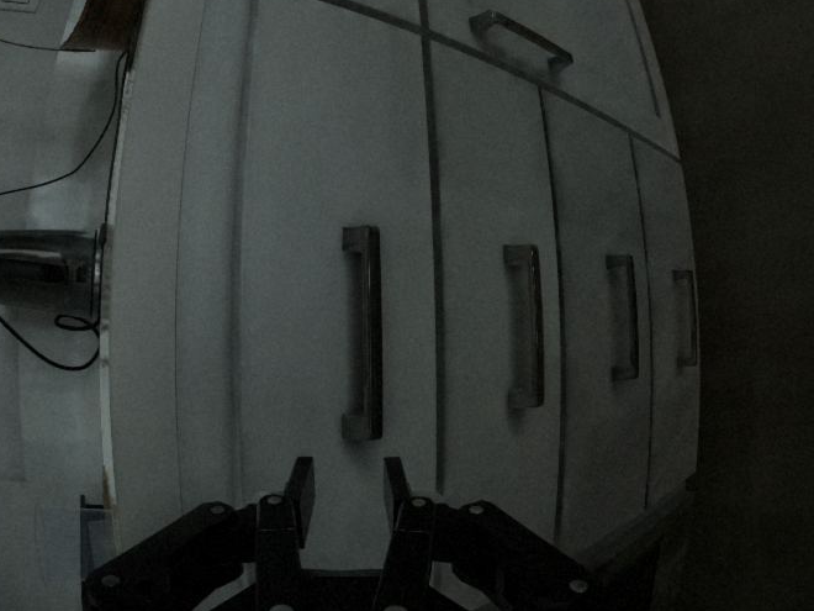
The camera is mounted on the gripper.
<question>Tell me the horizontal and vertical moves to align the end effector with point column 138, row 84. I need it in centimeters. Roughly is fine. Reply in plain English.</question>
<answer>That's 13 cm to the left and 19 cm up.</answer>
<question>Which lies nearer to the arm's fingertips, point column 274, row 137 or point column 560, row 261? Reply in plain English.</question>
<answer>Go with point column 274, row 137.</answer>
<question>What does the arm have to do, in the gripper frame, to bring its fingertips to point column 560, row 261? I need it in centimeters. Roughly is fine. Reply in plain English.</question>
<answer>The TCP reaches point column 560, row 261 after a tool-frame translation of 21 cm to the right, 8 cm up and 28 cm forward.</answer>
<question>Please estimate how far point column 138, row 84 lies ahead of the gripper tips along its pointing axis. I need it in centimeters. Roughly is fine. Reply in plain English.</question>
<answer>Roughly 8 cm.</answer>
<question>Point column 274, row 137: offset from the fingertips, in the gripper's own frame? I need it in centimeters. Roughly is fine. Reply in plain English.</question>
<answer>The fingertips will meet point column 274, row 137 after a gripper-frame move of 5 cm to the left, 17 cm up and 14 cm forward.</answer>
